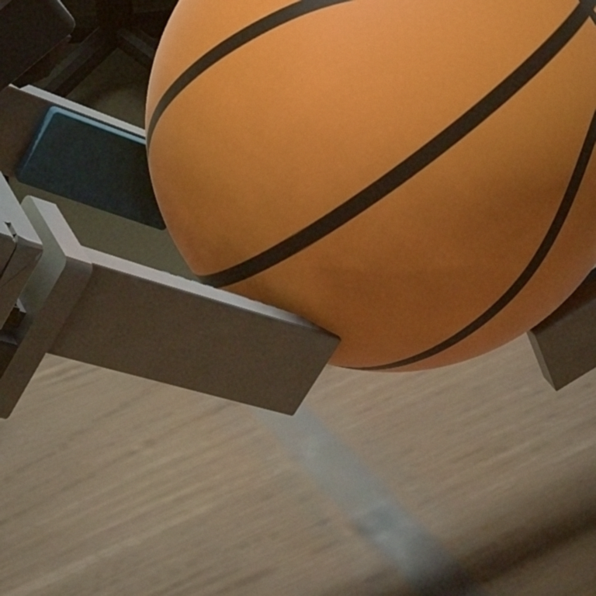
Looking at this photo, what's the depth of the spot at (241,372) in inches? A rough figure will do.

Somewhere near 15 in.

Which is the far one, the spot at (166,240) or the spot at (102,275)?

The spot at (166,240) is farther.

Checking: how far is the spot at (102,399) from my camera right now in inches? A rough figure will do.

The depth is 25 in.

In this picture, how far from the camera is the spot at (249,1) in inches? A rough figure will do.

I'd say 15 in.

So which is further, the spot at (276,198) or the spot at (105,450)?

The spot at (105,450) is farther.

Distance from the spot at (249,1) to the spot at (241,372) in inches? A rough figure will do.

Close to 3 in.

